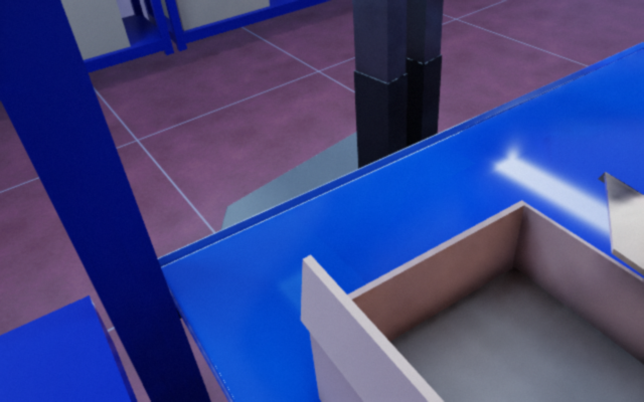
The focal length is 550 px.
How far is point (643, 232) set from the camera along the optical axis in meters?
0.240

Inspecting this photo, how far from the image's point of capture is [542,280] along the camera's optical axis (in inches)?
10.47

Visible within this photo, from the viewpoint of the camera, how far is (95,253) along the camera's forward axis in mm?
280

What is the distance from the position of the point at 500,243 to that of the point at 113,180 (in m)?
0.188

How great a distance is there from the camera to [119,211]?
275 millimetres

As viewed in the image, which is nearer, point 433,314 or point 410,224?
point 433,314

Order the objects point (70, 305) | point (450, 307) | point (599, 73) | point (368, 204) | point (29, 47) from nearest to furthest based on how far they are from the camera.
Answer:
point (29, 47)
point (450, 307)
point (70, 305)
point (368, 204)
point (599, 73)

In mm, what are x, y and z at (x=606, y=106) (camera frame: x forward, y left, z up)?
(428, -221, 74)

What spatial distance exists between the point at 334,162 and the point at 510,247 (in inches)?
43.39

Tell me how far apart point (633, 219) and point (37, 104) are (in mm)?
263

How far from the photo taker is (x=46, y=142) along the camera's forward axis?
23.9cm

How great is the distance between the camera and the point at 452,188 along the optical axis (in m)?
0.364

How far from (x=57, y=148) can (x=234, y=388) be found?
0.136m

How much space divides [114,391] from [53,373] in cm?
3.6

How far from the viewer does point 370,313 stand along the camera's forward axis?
23.3 centimetres

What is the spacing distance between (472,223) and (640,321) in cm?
12.3

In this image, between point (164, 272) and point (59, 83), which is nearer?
point (59, 83)

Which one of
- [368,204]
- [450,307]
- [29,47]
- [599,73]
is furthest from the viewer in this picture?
[599,73]

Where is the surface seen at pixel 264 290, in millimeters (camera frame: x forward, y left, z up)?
(307, 32, -50)

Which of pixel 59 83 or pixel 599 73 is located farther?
pixel 599 73

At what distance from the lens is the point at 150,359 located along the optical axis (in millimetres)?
338

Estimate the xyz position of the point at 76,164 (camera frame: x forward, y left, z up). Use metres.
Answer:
(0.251, 0.111, 0.017)

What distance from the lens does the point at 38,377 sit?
27.4 cm
